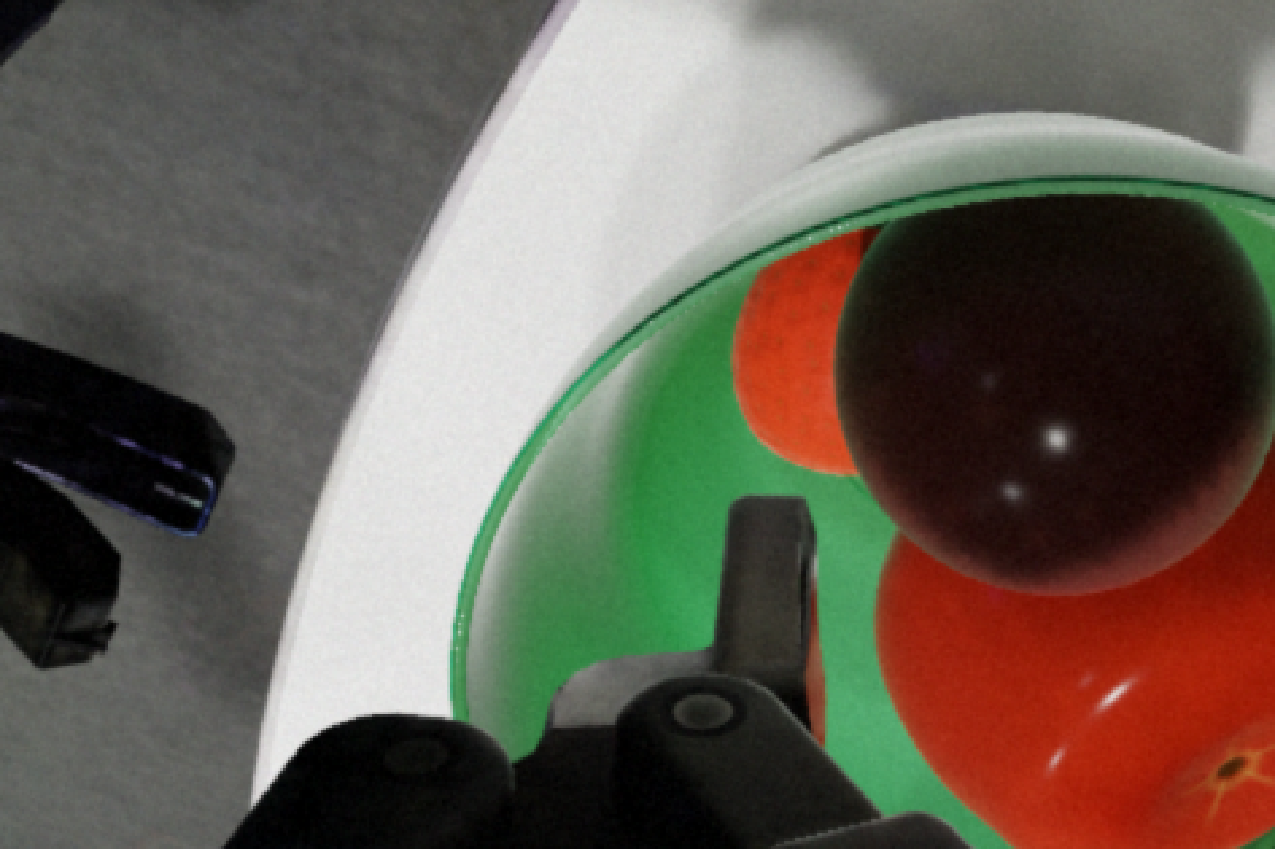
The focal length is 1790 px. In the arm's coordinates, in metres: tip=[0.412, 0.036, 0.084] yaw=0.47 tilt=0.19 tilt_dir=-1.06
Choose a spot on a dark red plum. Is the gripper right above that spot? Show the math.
Dark red plum: at (1009, 373)
Where the gripper would land: (1094, 413)
Gap right in the image ~ -0.008 m
Gap up in the image ~ 0.003 m
Image right, in the arm's axes = (cos(yaw), sin(yaw)) = (cos(0.47), sin(0.47)) = (0.892, 0.453)
Image up, in the arm's axes = (-sin(yaw), cos(yaw)) = (-0.453, 0.892)
Move = gap right * image right + gap up * image up = -0.008 * (0.892, 0.453) + 0.003 * (-0.453, 0.892) = (-0.008, -0.001) m
Goal = tip + move = (0.412, 0.036) + (-0.008, -0.001) = (0.404, 0.035) m
Distance to move = sqrt((-0.008)**2 + (-0.001)**2) = 0.008 m
Lined up (within 0.02 m)? 0.008 < 0.02, so yes
